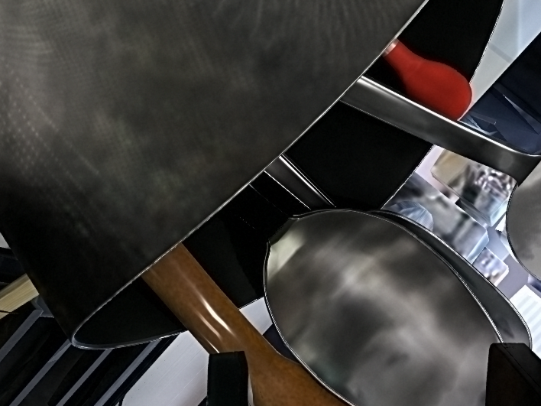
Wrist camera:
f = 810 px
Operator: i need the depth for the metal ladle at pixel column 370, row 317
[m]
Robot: 0.312 m.
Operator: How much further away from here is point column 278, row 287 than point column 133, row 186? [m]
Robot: 0.084 m.
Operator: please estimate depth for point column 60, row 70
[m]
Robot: 0.239 m.
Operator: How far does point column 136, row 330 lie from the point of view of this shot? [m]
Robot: 0.295 m.
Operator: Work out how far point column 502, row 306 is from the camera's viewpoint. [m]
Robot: 0.318 m.
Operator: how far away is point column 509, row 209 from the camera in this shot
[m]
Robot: 0.335 m.
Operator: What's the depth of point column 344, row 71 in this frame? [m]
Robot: 0.213 m.
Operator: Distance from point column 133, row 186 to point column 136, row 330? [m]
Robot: 0.087 m.
